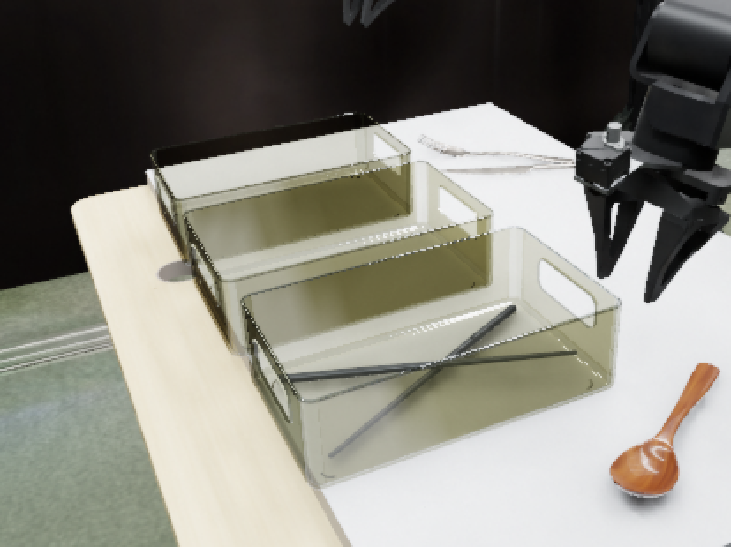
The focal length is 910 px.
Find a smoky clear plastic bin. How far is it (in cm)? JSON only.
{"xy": [329, 434], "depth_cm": 60.2}
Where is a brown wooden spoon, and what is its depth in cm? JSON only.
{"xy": [633, 475], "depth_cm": 61.4}
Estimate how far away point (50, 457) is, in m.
1.594
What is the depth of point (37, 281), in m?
2.150
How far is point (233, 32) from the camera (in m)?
2.204
